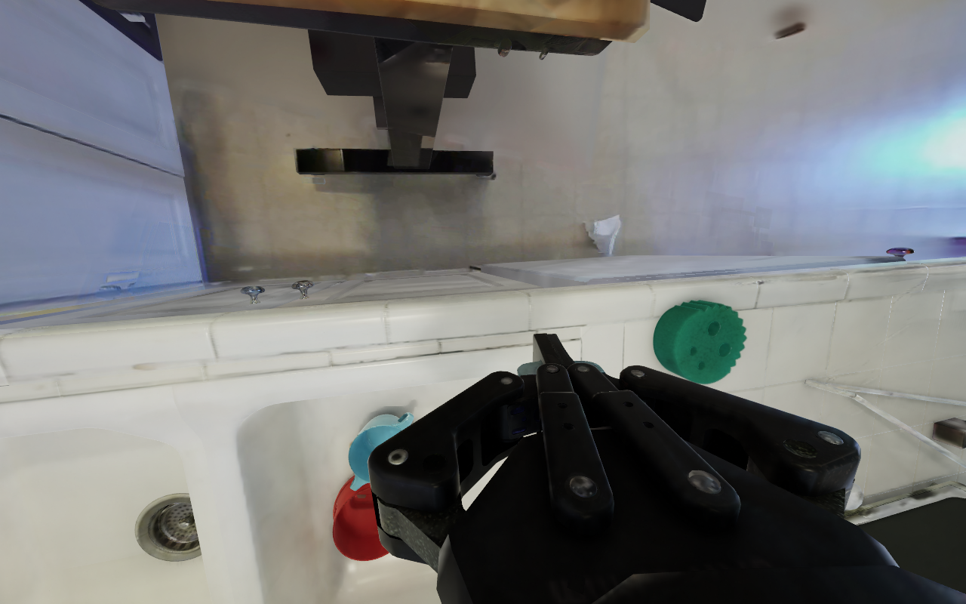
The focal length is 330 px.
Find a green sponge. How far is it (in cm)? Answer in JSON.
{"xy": [696, 339], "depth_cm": 37.2}
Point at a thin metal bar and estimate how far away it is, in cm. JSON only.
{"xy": [943, 451], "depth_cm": 40.8}
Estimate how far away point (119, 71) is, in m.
0.756
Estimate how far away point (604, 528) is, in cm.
6.3
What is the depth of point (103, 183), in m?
0.707
